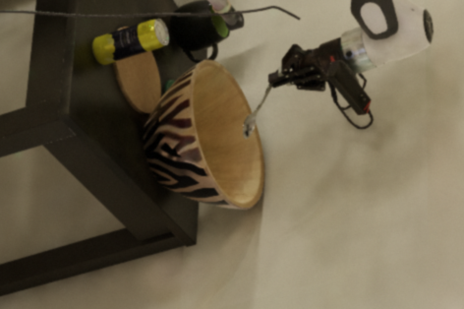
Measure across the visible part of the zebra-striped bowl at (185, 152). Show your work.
Actual size ≈ 27.1 cm
Edges: (179, 77), (223, 207)
Size in the image = √((223 - 179)² + (207 - 77)²) = 137 px
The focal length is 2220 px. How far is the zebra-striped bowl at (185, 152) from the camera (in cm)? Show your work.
Depth = focal length · actual size / size in the image = 2220 · 27.1 / 137 = 439.1 cm
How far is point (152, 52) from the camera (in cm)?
460.3
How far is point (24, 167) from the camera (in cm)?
492.2
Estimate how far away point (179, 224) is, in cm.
450.5
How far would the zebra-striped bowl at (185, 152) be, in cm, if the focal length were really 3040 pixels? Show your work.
Depth = focal length · actual size / size in the image = 3040 · 27.1 / 137 = 601.3 cm
